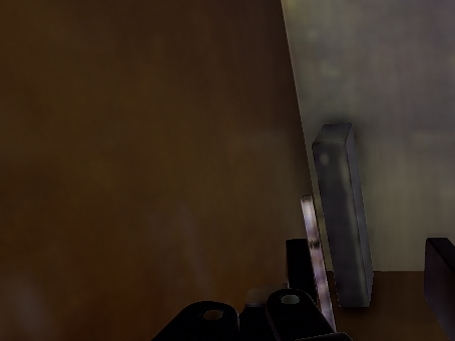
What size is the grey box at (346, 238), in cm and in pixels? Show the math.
Real span ≈ 13.0 cm
Edge pixels: (330, 124), (356, 306)
Span in pixels = √((356 − 330)² + (306 − 124)²) = 184 px
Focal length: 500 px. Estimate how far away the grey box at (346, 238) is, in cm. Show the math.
Distance from the camera = focal length × real span / span in pixels = 500 × 13.0 / 184 = 35.3 cm
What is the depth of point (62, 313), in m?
0.12
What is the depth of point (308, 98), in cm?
35.1
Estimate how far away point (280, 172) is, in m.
0.30
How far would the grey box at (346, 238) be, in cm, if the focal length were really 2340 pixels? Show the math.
Distance from the camera = focal length × real span / span in pixels = 2340 × 13.0 / 184 = 165.3 cm
